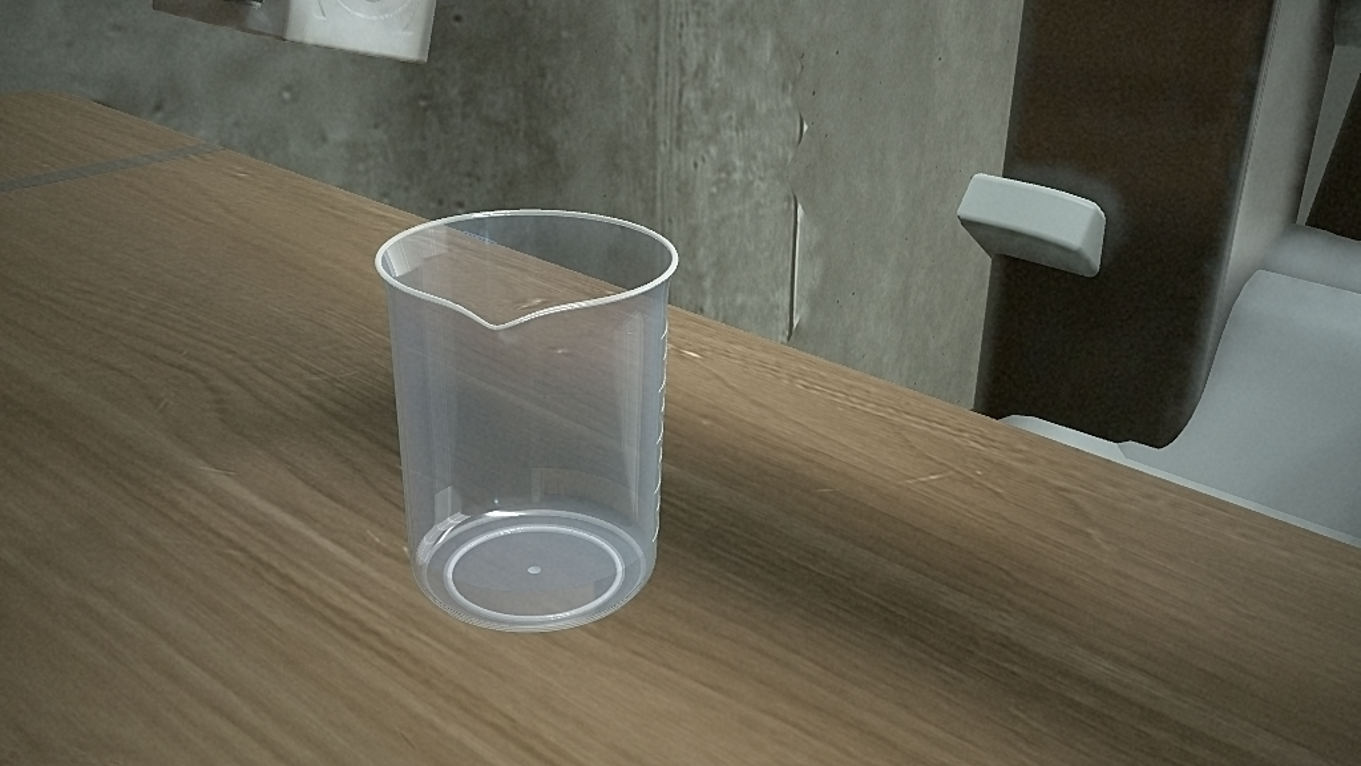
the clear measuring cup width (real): 0.07 m
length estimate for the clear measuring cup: 0.11 m
